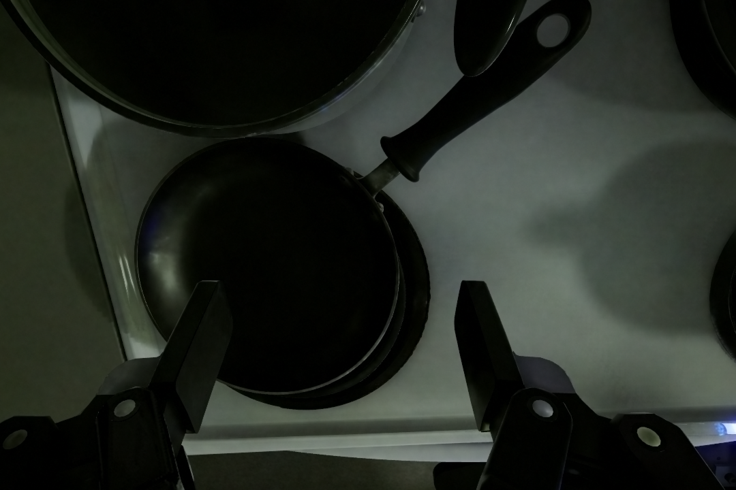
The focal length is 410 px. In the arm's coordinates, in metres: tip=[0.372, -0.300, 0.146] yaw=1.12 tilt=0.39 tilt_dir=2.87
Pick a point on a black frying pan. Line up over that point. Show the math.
Black frying pan: at (290, 288)
Spot straight below the gripper: (370, 207)
Error right in the image ≈ -0.068 m
Error up in the image ≈ -0.073 m
Image right, in the arm's axes = (cos(yaw), sin(yaw)) = (cos(1.12), sin(1.12)) = (0.436, 0.900)
Image up, in the arm's axes = (-sin(yaw), cos(yaw)) = (-0.900, 0.436)
Move = error right × image right + error up × image up = -0.068 × (0.436, 0.900) + (-0.073) × (-0.900, 0.436) = (0.036, -0.093) m
Target = tip + move = (0.372, -0.300) + (0.036, -0.093) = (0.408, -0.393) m
Distance to move = √(0.036² + (-0.093)²) = 0.100 m
Already lined up (within 0.02 m)? 0.100 ≥ 0.02, so no
